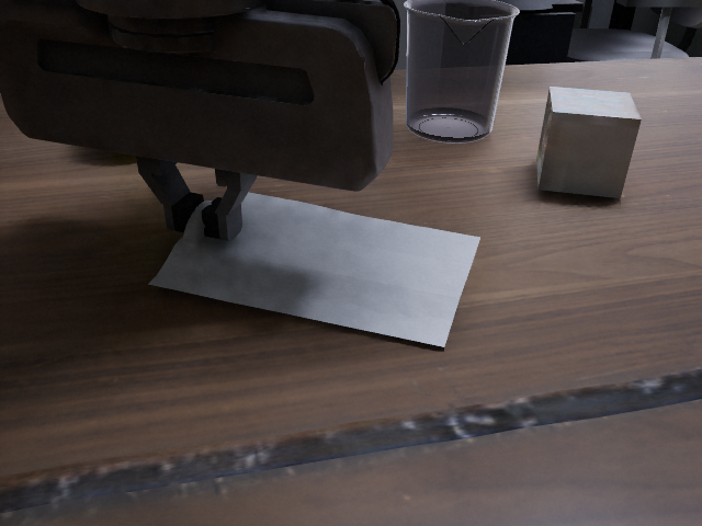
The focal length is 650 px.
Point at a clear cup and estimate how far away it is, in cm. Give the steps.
Location: (463, 99)
Opposite edges: (407, 71), (503, 71)
Apparent size = 503 − 407 = 96 px
True size ≈ 6.9 cm
Distance = focal length × true size ÷ apparent size = 650 × 6.9 ÷ 96 = 46.7 cm
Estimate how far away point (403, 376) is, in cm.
27.8
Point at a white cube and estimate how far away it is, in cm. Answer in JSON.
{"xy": [611, 121], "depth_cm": 39.8}
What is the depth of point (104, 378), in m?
0.273
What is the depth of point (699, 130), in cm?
53.0
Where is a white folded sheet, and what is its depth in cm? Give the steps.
Location: (434, 271)
Opposite edges: (184, 233), (461, 292)
Apparent size = √((461 − 184)² + (292 − 233)²) = 283 px
True size ≈ 14.7 cm
Distance = focal length × true size ÷ apparent size = 650 × 14.7 ÷ 283 = 33.8 cm
